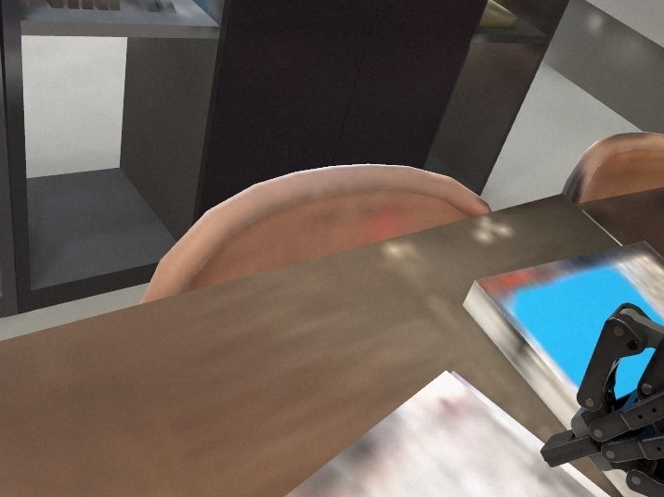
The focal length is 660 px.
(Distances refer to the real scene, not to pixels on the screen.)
I want to know how far point x=305, y=219 is from point x=269, y=190. A rough figure will do. Tell me briefly.
Looks like 0.07 meters.
Work out how far point x=310, y=482 is from point x=483, y=306. A rough figure will do. Tell me briefly.
0.30 meters
How far off is point x=483, y=306 from whoever took this picture? A rough figure will do. Tell me briefly.
Close to 0.61 meters.
between point x=644, y=134 and point x=269, y=190 which is further from camera
Tell me briefly.
Looks like point x=644, y=134.
Point x=511, y=454 is how far from the camera? A rough figure will do. Tell me briefly.
0.40 meters, roughly.
Report the depth value at point x=556, y=403. A rough figure will do. Tell me briefly.
It's roughly 0.54 meters from the lens.
Which object has the greater depth, point x=305, y=219 or point x=310, y=482? Tell me briefly.
It's point x=305, y=219.
For the log: distance between point x=511, y=454 and point x=556, y=403? A rough figure will do. Tell me briefly.
Just about 0.16 meters.
